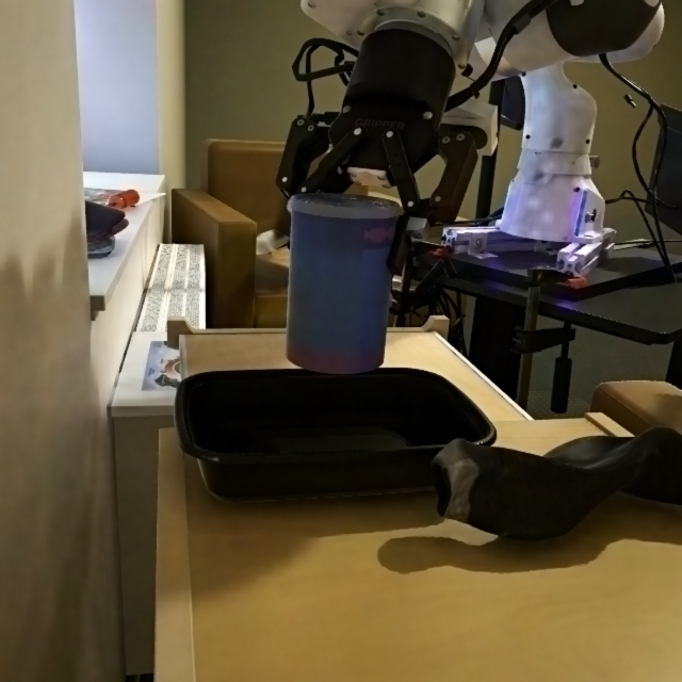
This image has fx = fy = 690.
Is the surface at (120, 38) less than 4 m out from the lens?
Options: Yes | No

Yes

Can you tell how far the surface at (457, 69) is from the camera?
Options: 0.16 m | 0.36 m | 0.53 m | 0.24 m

0.53 m

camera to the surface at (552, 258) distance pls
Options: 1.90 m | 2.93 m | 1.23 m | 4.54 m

1.23 m

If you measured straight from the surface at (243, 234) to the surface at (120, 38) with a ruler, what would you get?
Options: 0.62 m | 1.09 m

0.62 m

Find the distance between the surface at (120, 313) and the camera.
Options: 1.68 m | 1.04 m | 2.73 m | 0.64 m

1.04 m

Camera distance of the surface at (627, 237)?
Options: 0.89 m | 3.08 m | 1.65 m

1.65 m

